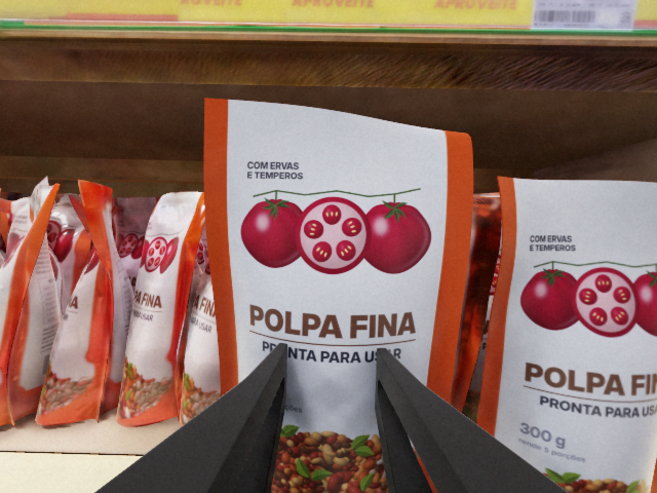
Compute the depth of the standing white sachet near (164, 334) in camera coordinates. Report lengths in mm. Answer in a sentence.
=> In this image, the depth of the standing white sachet near (164, 334) is roughly 172 mm.
Is the surface at (626, 207) further away from the camera than the surface at (160, 354)? (yes/no)
=> no
Who's closer to the camera, the surface at (536, 165) or the surface at (655, 263)? Answer in a sentence.
=> Measured from the camera, the closer of the surface at (536, 165) and the surface at (655, 263) is the surface at (655, 263).
Calculate the distance from the surface at (514, 202) to the standing white sachet near (164, 334). Report lengths in mm. Answer in a sentence.
=> In the real scene, the surface at (514, 202) and the standing white sachet near (164, 334) are separated by 231 mm, point to point.
Please give distance of the surface at (243, 256) from the surface at (655, 263). Report lengths in mm. Answer in a sentence.
=> The 3D distance between the surface at (243, 256) and the surface at (655, 263) comes to 189 mm.
